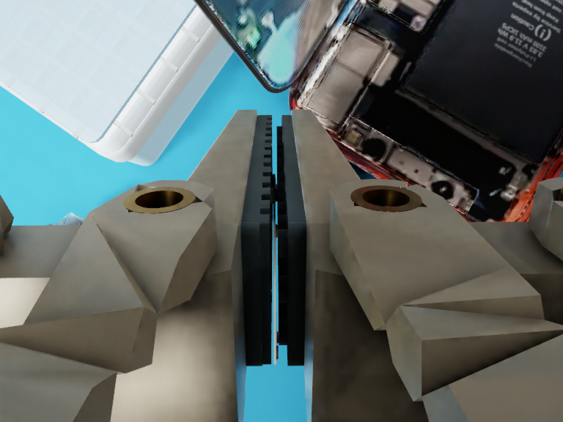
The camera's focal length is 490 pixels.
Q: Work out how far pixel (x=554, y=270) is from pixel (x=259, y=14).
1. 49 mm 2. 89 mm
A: 2
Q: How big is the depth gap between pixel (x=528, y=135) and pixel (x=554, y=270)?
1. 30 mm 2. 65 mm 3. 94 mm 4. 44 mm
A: 3
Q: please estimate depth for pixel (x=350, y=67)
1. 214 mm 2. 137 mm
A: 2
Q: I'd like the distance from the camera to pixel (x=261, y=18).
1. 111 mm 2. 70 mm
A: 1
